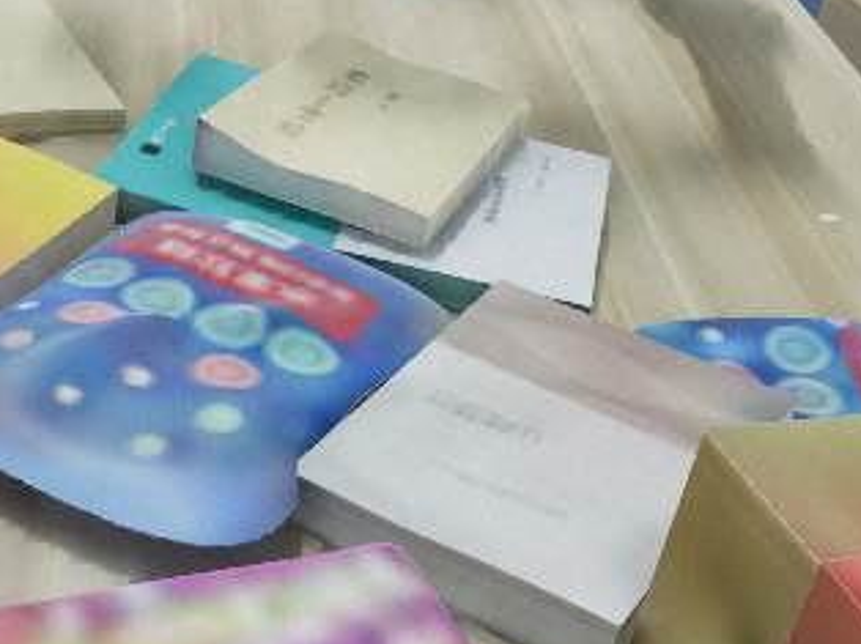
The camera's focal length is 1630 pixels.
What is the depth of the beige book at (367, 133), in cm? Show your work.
Actual size ≈ 14.8 cm
Edge pixels: (238, 88), (484, 174)
Apparent size = sqrt((484 - 238)^2 + (174 - 88)^2) = 261 px
Distance from the camera = focal length * actual size / apparent size = 1630 * 14.8 / 261 = 92.4 cm
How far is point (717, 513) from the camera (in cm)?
57.2
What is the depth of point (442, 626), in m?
0.557
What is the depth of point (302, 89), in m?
0.946
